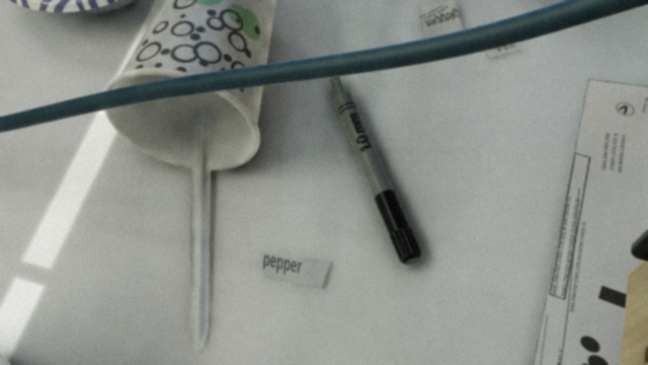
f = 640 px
Of the two, the marker at pixel (356, 129) and the teal cable at pixel (266, 73), the farther is the marker.
The camera depth at the stirrer at pixel (201, 283) is 354 millimetres.
From the point at (610, 175) to the teal cable at pixel (266, 73) it is 219 millimetres.
